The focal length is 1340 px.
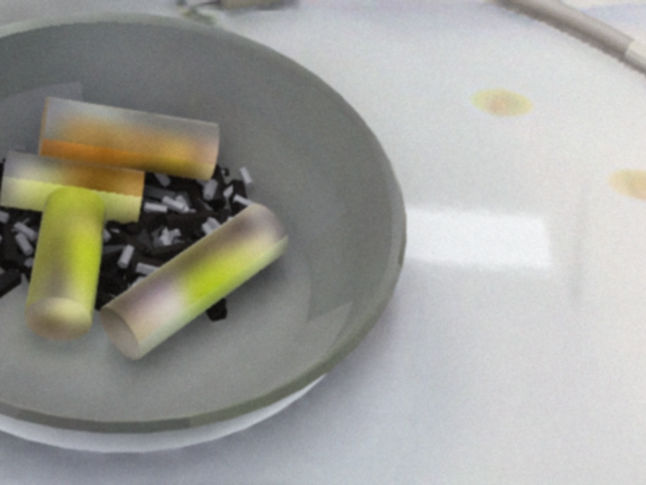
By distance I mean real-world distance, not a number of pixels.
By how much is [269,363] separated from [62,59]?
0.070 metres

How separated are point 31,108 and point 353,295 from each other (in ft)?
0.234

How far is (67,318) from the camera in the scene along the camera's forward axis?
0.716ft

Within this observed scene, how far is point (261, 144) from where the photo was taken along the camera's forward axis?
0.249m

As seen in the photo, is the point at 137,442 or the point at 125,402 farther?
the point at 125,402

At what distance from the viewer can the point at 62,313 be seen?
0.217 meters

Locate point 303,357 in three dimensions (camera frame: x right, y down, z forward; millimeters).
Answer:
(-3, 19, 219)

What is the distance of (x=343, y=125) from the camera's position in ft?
0.780

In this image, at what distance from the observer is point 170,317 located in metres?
0.220

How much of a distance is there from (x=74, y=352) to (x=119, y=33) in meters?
0.061

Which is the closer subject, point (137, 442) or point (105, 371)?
point (137, 442)

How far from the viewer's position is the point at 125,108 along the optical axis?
0.252 metres

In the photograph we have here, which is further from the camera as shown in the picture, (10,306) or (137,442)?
(10,306)

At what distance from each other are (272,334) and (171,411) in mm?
24

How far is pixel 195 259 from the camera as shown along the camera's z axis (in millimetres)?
225

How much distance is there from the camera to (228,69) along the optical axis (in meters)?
0.248

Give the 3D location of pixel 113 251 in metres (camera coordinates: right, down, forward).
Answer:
(-0.037, 0.002, 0.234)

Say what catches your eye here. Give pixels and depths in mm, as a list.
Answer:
- small yellow-green cylinder [67,270]: 219 mm
